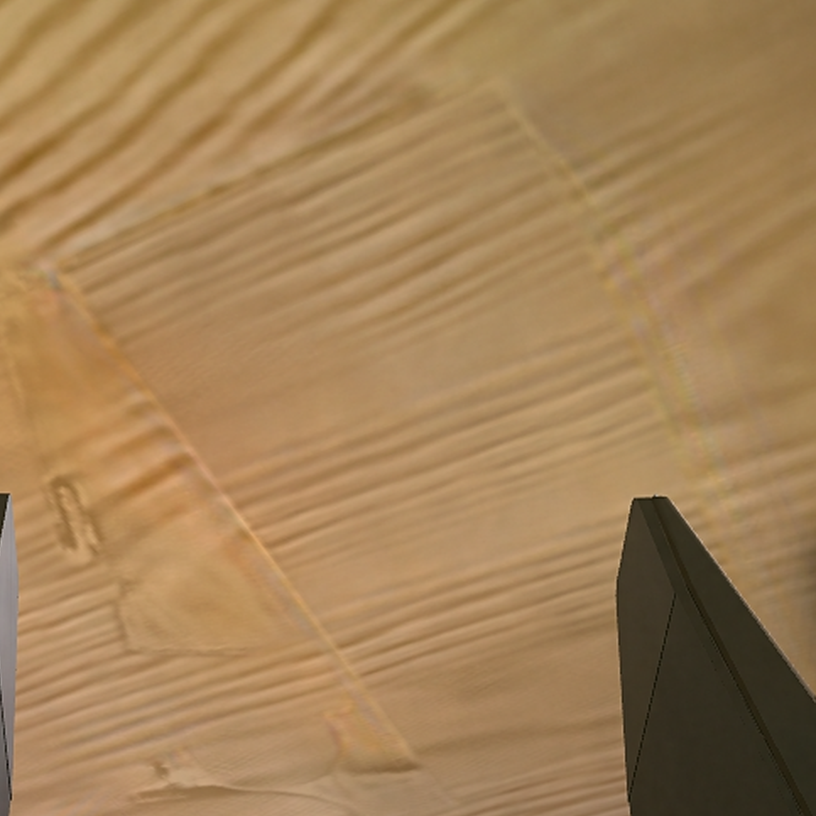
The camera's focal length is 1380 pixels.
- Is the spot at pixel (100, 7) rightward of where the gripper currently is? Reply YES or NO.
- NO
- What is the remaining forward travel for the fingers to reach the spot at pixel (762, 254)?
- roughly 9.9 cm
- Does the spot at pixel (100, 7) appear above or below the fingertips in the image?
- above
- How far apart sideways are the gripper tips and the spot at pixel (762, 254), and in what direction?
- right: 7.7 cm
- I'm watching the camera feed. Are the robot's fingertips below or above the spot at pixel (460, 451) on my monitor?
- below
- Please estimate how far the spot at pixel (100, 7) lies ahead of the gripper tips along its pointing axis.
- roughly 9.7 cm
